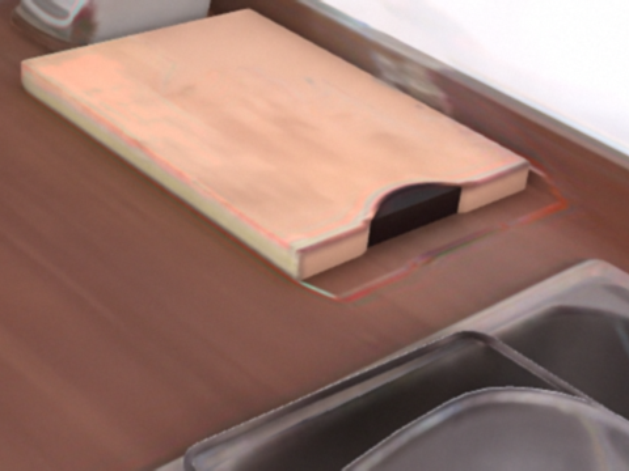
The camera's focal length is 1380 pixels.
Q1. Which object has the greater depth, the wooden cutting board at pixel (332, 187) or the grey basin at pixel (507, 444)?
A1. The wooden cutting board is the farther one.

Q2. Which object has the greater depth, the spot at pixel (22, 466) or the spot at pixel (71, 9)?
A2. The spot at pixel (71, 9) is the farther one.

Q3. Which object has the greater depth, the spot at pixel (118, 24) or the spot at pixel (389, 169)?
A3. The spot at pixel (118, 24) is the farther one.

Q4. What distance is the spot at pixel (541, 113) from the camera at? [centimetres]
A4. 106.2 cm.

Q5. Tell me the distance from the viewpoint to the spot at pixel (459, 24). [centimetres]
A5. The camera is 110.1 cm from the spot at pixel (459, 24).

